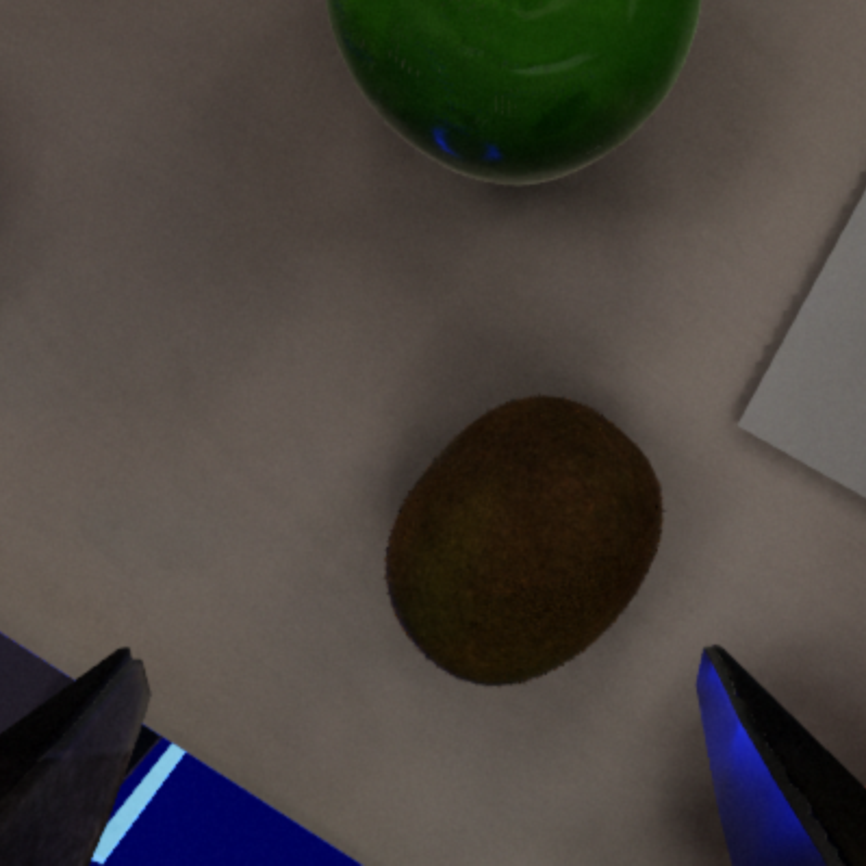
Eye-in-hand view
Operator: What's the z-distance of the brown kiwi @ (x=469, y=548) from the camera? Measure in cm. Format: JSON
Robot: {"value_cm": 14.7}
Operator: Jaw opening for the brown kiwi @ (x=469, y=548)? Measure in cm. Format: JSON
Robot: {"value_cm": 6.7}
